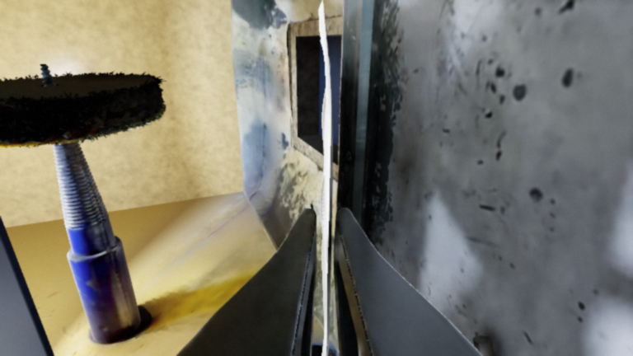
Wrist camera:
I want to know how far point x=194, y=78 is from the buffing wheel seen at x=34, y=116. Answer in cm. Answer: ~29.4 cm
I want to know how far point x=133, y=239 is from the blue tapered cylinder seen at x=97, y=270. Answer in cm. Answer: ~16.7 cm
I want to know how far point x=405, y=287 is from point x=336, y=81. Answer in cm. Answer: ~31.0 cm
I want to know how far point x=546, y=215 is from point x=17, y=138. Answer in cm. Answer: ~21.2 cm
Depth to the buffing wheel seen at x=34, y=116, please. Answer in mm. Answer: ~154 mm
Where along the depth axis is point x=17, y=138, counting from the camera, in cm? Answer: ~15.5 cm
